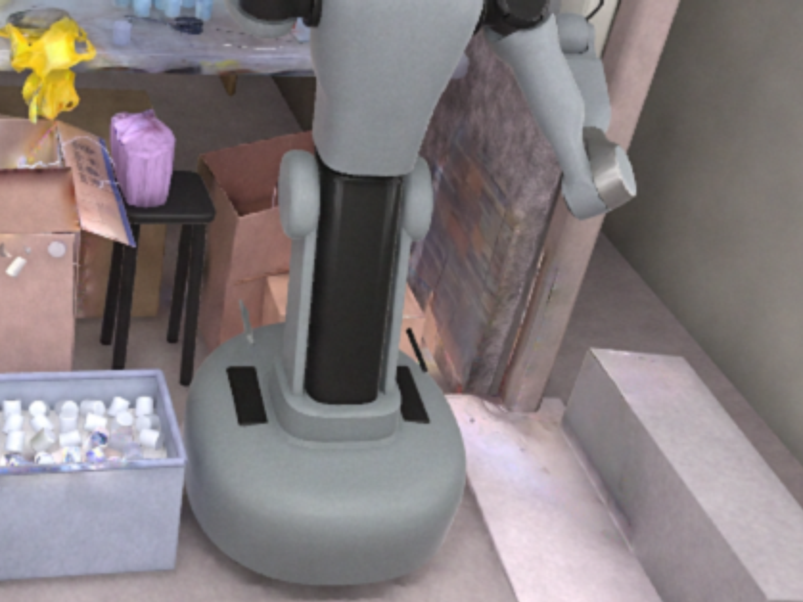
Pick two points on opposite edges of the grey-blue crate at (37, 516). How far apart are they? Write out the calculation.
Real size ≈ 39.6 cm
Edges: (54, 372), (67, 576)
Size in pixels = √((67 − 54)² + (576 − 372)²) = 204 px
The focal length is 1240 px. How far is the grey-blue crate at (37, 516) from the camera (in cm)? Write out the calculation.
Distance = focal length × real size ÷ size in pixels = 1240 × 39.6 ÷ 204 = 240.7 cm
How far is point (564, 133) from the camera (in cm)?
212.9
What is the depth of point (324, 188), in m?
2.25
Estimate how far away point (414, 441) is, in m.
2.44
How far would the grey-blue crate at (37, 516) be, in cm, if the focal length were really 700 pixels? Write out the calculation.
Distance = focal length × real size ÷ size in pixels = 700 × 39.6 ÷ 204 = 135.9 cm
